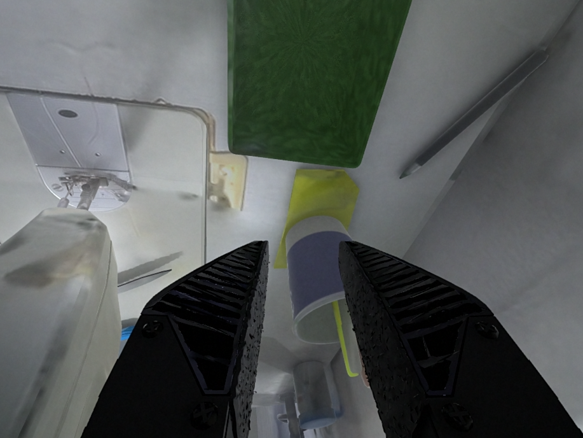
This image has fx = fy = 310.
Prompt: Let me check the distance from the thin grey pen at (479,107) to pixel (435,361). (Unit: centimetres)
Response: about 24.2 centimetres

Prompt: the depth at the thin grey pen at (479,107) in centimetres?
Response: about 24.2 centimetres

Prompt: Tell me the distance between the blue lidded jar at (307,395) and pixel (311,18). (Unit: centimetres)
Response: about 54.1 centimetres

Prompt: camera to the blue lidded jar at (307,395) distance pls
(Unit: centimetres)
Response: about 52.4 centimetres

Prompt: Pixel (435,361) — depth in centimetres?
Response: about 6.3 centimetres

